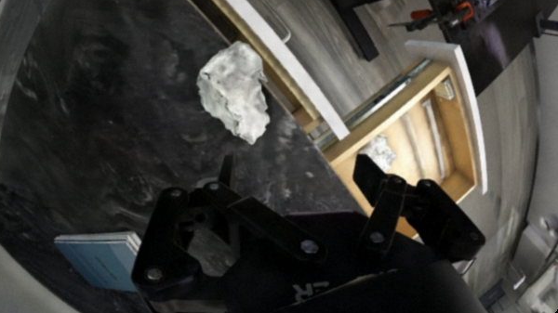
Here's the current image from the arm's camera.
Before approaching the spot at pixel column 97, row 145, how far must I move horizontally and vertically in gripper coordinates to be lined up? 24.3 cm to the left, then 2.7 cm down
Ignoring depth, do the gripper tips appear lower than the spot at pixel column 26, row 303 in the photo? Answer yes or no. no
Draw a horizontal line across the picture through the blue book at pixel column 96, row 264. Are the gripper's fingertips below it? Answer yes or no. no
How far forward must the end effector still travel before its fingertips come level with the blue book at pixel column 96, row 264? 8.1 cm
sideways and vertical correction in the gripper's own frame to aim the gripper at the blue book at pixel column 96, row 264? 34.6 cm to the left, then 27.2 cm down
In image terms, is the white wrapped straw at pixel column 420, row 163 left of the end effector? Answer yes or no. no
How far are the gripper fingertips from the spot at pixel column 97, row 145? 26.3 cm
